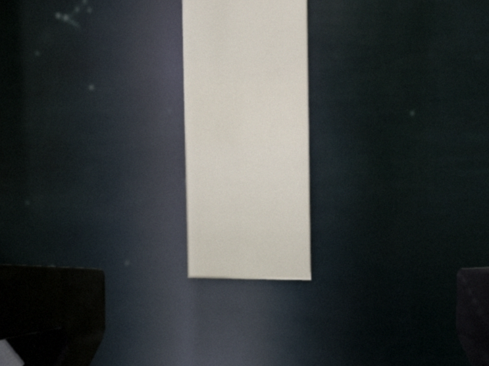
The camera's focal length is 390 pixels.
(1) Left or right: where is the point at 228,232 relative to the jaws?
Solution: left
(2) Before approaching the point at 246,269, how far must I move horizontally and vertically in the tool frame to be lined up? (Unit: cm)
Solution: 1.5 cm left, then 2.2 cm down
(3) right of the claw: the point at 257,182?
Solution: no
